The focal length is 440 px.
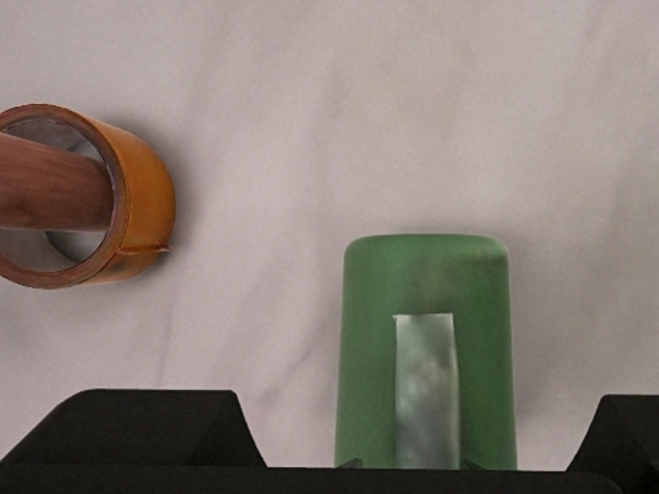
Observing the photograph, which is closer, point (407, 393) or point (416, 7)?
point (407, 393)

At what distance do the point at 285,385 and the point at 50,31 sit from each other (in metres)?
0.252

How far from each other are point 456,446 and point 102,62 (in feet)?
0.949

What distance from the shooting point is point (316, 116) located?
263mm

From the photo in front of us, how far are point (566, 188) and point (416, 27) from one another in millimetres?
124

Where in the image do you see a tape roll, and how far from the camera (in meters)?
[122, 244], 0.247 meters

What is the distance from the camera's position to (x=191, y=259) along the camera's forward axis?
0.280 metres

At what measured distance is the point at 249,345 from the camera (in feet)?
0.893

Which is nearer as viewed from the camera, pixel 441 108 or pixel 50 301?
pixel 441 108

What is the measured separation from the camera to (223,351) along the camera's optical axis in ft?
0.904

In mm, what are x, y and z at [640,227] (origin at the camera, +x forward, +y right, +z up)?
(222, 173, 11)

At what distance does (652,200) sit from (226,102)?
0.249 m

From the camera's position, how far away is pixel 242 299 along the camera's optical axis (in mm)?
273

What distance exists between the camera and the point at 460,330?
0.549ft

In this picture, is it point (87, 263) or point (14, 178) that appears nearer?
point (14, 178)

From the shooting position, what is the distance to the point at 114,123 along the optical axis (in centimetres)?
29.0

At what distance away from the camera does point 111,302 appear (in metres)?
0.291

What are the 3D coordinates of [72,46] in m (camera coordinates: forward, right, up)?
(0.295, -0.147, 0.117)
